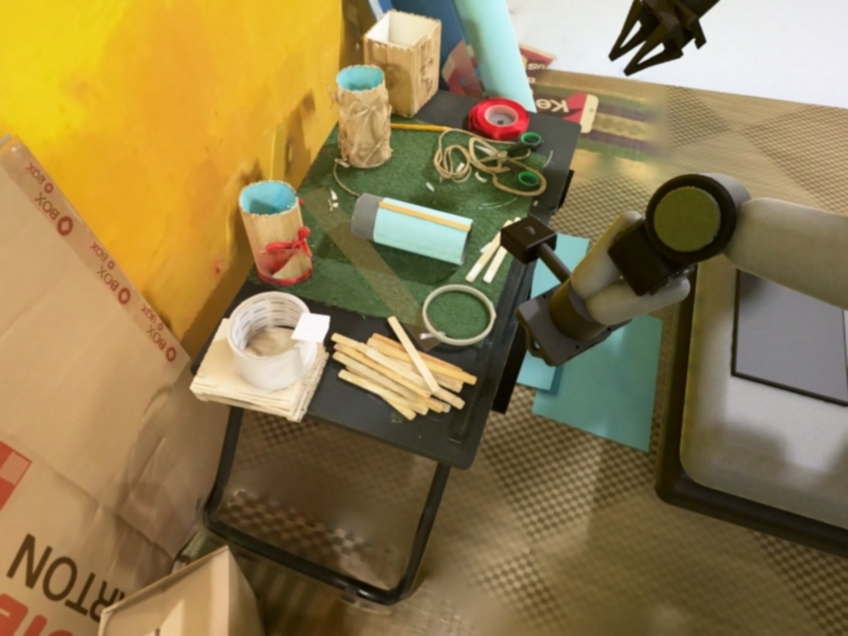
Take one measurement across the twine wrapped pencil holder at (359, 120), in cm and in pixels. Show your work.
Actual size ≈ 8.1 cm
Edges: (337, 132), (389, 128)
Size in pixels = sqrt((389 - 337)^2 + (132 - 128)^2) = 52 px
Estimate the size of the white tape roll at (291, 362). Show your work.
Actual size ≈ 11.3 cm
Edges: (250, 382), (293, 296)
Size in pixels = sqrt((293 - 250)^2 + (382 - 296)^2) = 96 px
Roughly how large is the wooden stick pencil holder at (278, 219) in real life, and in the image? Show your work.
Actual size ≈ 14.4 cm
Edges: (265, 181), (290, 283)
Size in pixels = sqrt((290 - 265)^2 + (283 - 181)^2) = 105 px
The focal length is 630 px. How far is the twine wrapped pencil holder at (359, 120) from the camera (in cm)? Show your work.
Distance from the camera = focal length * actual size / size in pixels = 630 * 8.1 / 52 = 98.1 cm
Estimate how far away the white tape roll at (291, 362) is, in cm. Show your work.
Distance from the camera = focal length * actual size / size in pixels = 630 * 11.3 / 96 = 74.2 cm
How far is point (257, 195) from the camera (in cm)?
81.5
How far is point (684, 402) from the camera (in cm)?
91.8
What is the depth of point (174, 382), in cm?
82.1
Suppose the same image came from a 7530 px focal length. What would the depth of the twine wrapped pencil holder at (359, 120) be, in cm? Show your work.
Distance from the camera = focal length * actual size / size in pixels = 7530 * 8.1 / 52 = 1172.9 cm
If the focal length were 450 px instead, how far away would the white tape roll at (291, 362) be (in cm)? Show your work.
Distance from the camera = focal length * actual size / size in pixels = 450 * 11.3 / 96 = 53.0 cm
